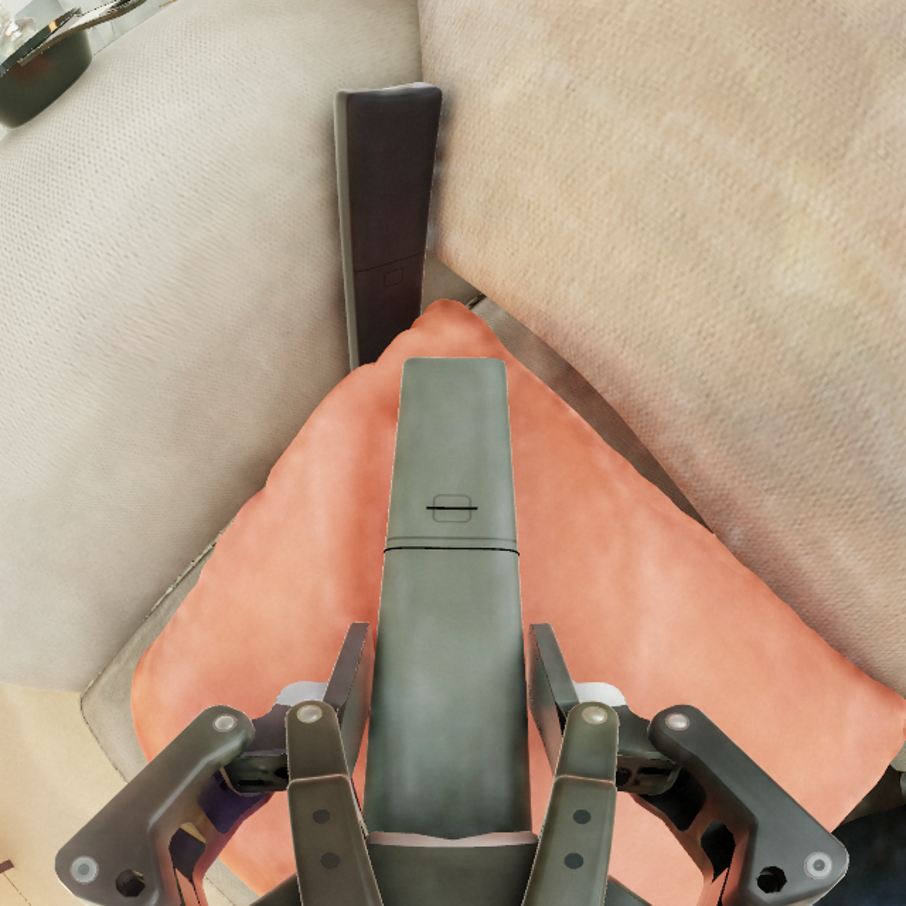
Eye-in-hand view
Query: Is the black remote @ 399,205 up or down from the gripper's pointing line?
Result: up
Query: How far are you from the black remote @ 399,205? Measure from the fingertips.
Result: 20.2 centimeters
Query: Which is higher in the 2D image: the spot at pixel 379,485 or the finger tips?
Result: the spot at pixel 379,485
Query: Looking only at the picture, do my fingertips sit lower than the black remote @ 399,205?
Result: yes
